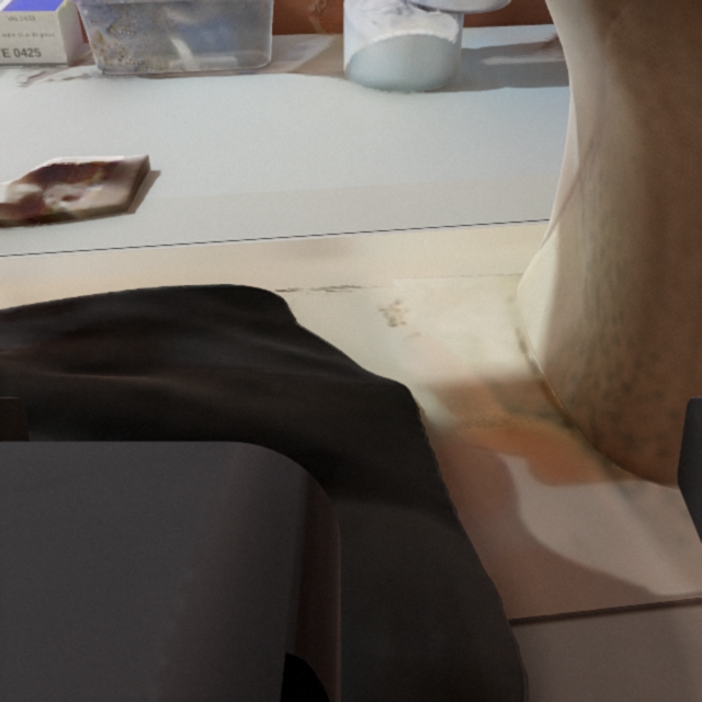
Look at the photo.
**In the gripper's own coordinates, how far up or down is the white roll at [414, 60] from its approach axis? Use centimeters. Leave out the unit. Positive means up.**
6.1

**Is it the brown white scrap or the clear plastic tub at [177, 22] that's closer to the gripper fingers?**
brown white scrap

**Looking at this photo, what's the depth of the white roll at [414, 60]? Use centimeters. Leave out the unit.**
43.3

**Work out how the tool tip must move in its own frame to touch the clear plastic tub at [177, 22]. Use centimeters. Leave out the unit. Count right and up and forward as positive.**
[-9.6, 8.1, 36.6]

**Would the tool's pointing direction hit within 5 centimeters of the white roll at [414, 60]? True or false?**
false

